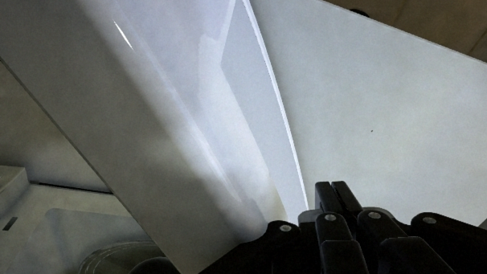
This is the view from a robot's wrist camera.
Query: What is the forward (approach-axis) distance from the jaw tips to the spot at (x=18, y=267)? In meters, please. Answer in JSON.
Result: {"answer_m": 0.175}
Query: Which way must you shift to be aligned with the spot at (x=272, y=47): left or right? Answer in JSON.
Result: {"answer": "left"}
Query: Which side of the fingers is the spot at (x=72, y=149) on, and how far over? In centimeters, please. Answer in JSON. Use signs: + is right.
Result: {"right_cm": -30.7}
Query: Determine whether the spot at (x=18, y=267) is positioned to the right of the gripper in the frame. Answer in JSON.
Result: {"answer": false}
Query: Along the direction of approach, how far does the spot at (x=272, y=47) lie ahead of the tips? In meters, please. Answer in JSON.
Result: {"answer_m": 0.241}
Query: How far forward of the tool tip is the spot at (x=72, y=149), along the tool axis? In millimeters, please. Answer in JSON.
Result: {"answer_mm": 282}
